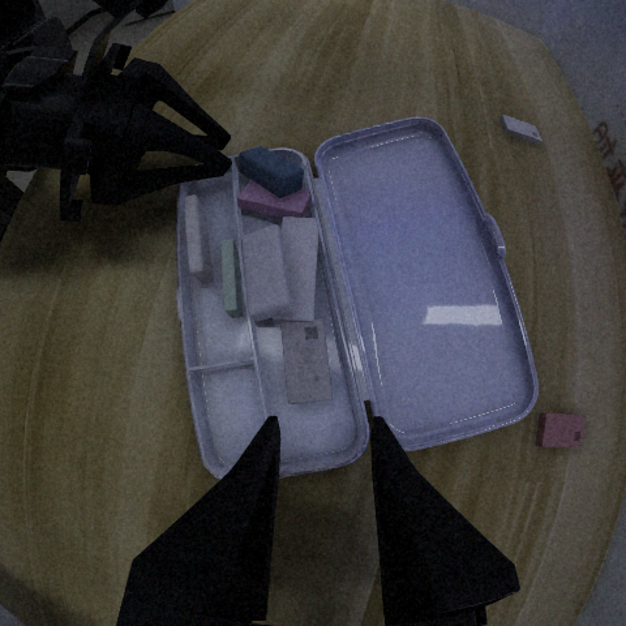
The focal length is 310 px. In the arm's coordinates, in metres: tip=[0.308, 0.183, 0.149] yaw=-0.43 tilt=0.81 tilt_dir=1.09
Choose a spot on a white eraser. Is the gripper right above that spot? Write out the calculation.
White eraser: at (308, 363)
Going straight down, the gripper lands at: (321, 415)
Gap right in the picture ≈ -0.007 m
Gap up in the picture ≈ 0.029 m
Picture right, in the arm's axes = (cos(yaw), sin(yaw)) = (cos(-0.43), sin(-0.43)) = (0.909, -0.417)
Picture up, in the arm's axes = (-sin(yaw), cos(yaw)) = (0.417, 0.909)
Move = gap right × picture right + gap up × picture up = -0.007 × (0.909, -0.417) + 0.029 × (0.417, 0.909) = (0.006, 0.029) m
New position = tip + move = (0.308, 0.183) + (0.006, 0.029) = (0.314, 0.212) m
Distance to move = √(0.006² + 0.029²) = 0.030 m
Lined up (within 0.02 m)? 0.030 ≥ 0.02, so no
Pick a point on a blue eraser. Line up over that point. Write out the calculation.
Blue eraser: at (252, 162)
Going straight down, the gripper lands at: (321, 415)
Gap right in the picture ≈ -0.044 m
Gap up in the picture ≈ 0.147 m
Picture right, in the arm's axes = (cos(yaw), sin(yaw)) = (cos(-0.43), sin(-0.43)) = (0.909, -0.417)
Picture up, in the arm's axes = (-sin(yaw), cos(yaw)) = (0.417, 0.909)
Move = gap right × picture right + gap up × picture up = -0.044 × (0.909, -0.417) + 0.147 × (0.417, 0.909) = (0.021, 0.152) m
New position = tip + move = (0.308, 0.183) + (0.021, 0.152) = (0.329, 0.335) m
Distance to move = √(0.021² + 0.152²) = 0.153 m
Already lined up (within 0.02 m)? 0.153 ≥ 0.02, so no
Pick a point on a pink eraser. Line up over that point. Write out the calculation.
Pink eraser: at (274, 206)
Going straight down, the gripper lands at: (321, 415)
Gap right in the picture ≈ -0.029 m
Gap up in the picture ≈ 0.119 m
Picture right, in the arm's axes = (cos(yaw), sin(yaw)) = (cos(-0.43), sin(-0.43)) = (0.909, -0.417)
Picture up, in the arm's axes = (-sin(yaw), cos(yaw)) = (0.417, 0.909)
Move = gap right × picture right + gap up × picture up = -0.029 × (0.909, -0.417) + 0.119 × (0.417, 0.909) = (0.023, 0.120) m
New position = tip + move = (0.308, 0.183) + (0.023, 0.120) = (0.331, 0.303) m
Distance to move = √(0.023² + 0.120²) = 0.122 m
Already lined up (within 0.02 m)? 0.122 ≥ 0.02, so no
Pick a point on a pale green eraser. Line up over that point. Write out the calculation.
Pale green eraser: at (232, 282)
Going straight down, the gripper lands at: (321, 415)
Gap right in the picture ≈ -0.049 m
Gap up in the picture ≈ 0.070 m
Picture right, in the arm's axes = (cos(yaw), sin(yaw)) = (cos(-0.43), sin(-0.43)) = (0.909, -0.417)
Picture up, in the arm's axes = (-sin(yaw), cos(yaw)) = (0.417, 0.909)
Move = gap right × picture right + gap up × picture up = -0.049 × (0.909, -0.417) + 0.070 × (0.417, 0.909) = (-0.015, 0.084) m
New position = tip + move = (0.308, 0.183) + (-0.015, 0.084) = (0.293, 0.267) m
Distance to move = √((-0.015)² + 0.084²) = 0.085 m
Already lined up (within 0.02 m)? 0.085 ≥ 0.02, so no
